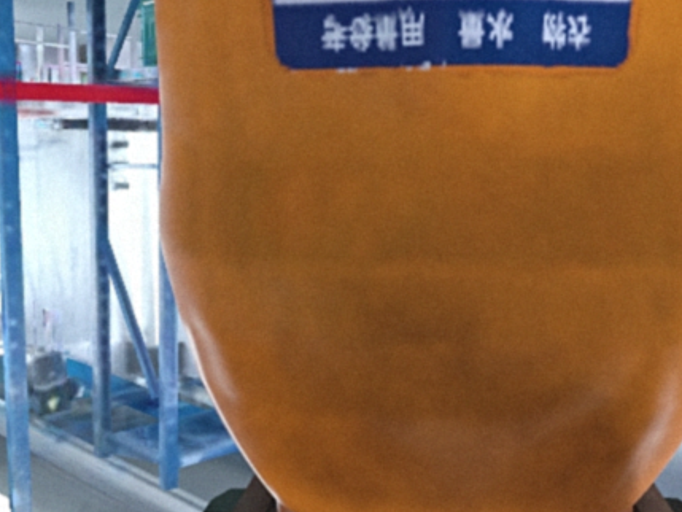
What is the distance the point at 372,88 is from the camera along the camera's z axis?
10.3cm

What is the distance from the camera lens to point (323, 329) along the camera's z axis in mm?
98

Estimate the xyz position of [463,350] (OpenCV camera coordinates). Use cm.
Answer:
(1.4, 1.1, 9.8)

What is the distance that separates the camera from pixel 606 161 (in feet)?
0.333

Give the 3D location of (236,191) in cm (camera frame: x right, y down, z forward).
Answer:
(-1.3, -0.8, 10.7)

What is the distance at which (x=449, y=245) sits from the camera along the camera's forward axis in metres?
0.098

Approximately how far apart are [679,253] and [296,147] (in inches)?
1.85

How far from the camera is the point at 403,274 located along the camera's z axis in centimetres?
9.7

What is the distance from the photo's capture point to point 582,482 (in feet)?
0.340

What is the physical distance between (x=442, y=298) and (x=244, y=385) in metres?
0.027

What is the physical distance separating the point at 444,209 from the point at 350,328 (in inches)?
0.69

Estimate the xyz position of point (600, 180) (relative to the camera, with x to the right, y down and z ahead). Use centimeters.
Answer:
(3.1, -0.9, 10.0)

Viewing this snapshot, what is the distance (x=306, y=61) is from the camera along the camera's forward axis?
105mm

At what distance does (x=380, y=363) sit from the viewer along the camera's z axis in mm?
98

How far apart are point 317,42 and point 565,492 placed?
0.062 metres

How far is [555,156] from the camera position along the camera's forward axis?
101 millimetres

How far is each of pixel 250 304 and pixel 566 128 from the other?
43 millimetres
